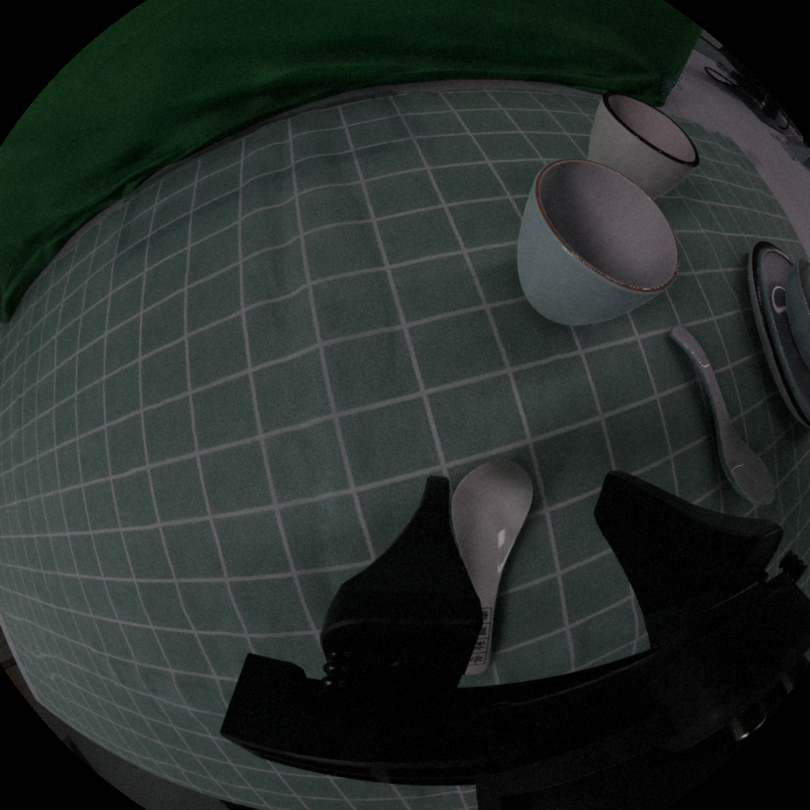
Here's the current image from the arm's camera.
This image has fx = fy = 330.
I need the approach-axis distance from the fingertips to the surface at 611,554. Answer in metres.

0.022 m

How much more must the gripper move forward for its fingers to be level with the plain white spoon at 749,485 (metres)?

0.019 m

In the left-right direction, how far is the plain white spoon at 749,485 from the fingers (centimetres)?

Right: 19.3 cm

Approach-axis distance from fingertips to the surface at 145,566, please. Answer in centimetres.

1.2 cm

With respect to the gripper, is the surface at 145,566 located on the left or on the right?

Left

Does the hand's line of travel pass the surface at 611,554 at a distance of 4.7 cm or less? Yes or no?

No

